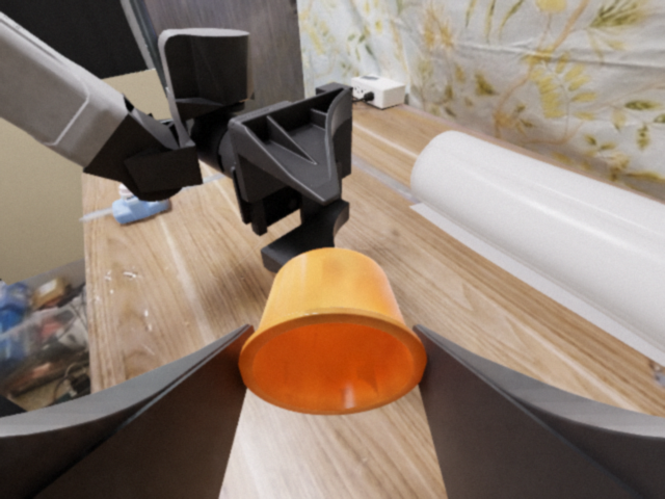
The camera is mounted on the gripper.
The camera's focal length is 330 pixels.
Of the two, the white cylinder at [524, 227] and the white power box at [386, 97], which one is farther back?
A) the white power box
B) the white cylinder
A)
How far away from the viewer does the orange cup at [341, 312] sit?
A) 5 cm
B) 9 cm
B)
Has the point at [638, 41] got more than 20 cm of space between it and the camera?
A) No
B) Yes
B)
